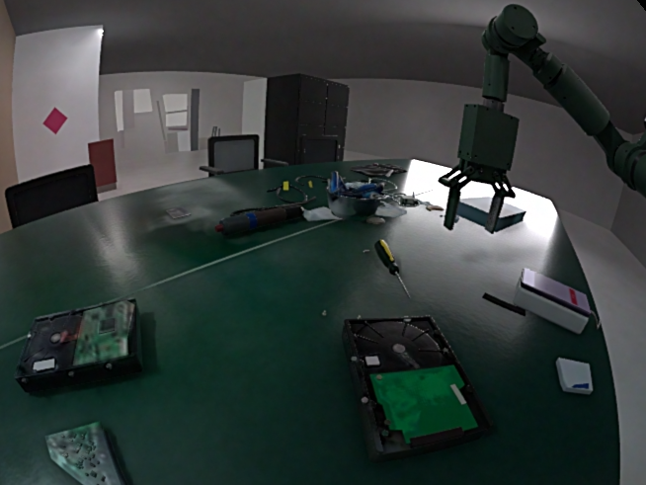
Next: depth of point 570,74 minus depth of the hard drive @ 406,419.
Around 7.8cm deeper.
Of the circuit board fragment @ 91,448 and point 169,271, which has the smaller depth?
The circuit board fragment @ 91,448 is nearer the lens.
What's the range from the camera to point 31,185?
Around 72.5cm.
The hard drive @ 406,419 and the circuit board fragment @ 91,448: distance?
Around 24.5cm.
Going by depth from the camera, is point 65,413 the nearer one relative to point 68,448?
no
